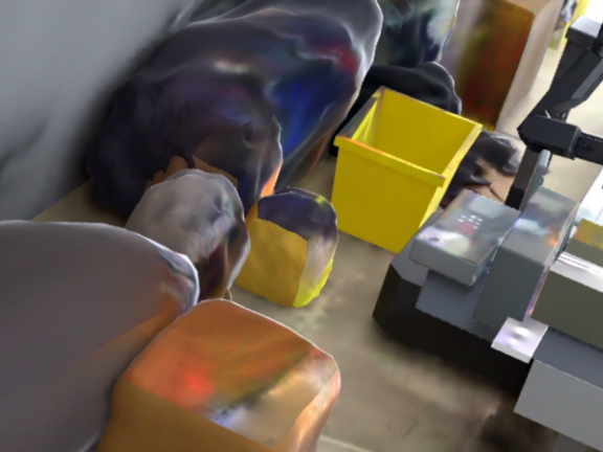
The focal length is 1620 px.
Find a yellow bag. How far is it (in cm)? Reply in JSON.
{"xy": [292, 221], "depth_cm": 524.4}
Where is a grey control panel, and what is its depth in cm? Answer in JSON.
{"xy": [467, 240], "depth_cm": 429.0}
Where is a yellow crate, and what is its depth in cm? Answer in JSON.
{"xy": [418, 140], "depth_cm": 623.3}
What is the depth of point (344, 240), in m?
5.858
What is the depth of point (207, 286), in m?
4.696
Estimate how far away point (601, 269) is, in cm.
416.5
